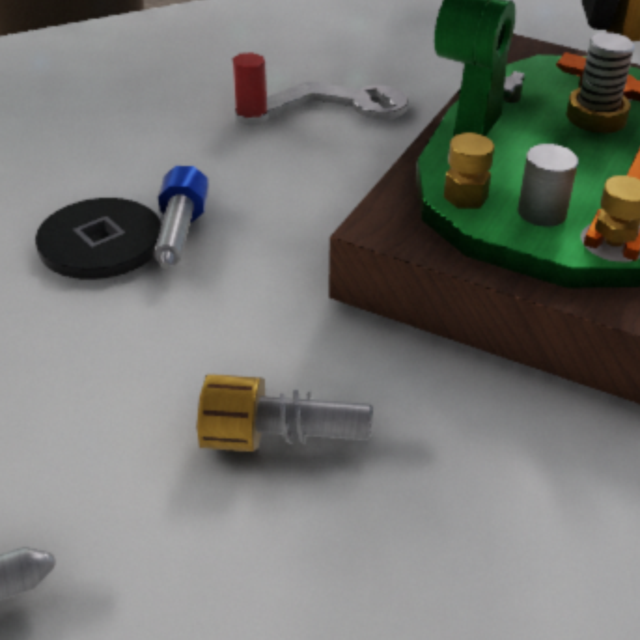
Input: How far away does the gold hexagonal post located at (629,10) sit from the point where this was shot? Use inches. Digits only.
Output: 12.6
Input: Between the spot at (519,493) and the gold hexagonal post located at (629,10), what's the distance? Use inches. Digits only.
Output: 7.4
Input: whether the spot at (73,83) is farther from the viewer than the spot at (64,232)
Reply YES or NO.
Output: YES
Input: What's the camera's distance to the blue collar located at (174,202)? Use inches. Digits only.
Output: 13.0
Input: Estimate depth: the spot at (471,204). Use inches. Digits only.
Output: 11.3
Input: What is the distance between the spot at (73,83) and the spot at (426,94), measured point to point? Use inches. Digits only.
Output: 6.3
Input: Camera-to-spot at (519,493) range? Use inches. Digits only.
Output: 9.8
